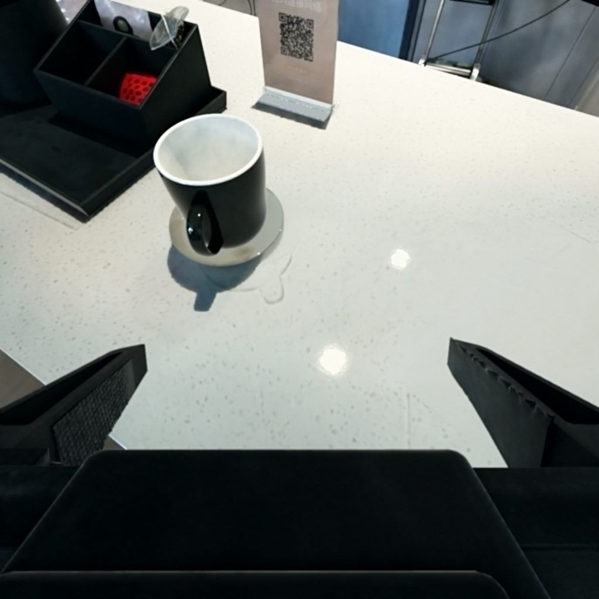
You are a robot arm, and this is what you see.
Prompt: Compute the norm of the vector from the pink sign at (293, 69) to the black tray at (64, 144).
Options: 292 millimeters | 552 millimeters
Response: 292 millimeters

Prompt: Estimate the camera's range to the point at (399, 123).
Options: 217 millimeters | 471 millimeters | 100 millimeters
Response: 471 millimeters

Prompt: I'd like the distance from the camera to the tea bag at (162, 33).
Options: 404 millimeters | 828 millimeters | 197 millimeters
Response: 404 millimeters

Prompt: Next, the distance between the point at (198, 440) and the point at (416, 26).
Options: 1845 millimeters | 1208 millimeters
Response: 1845 millimeters

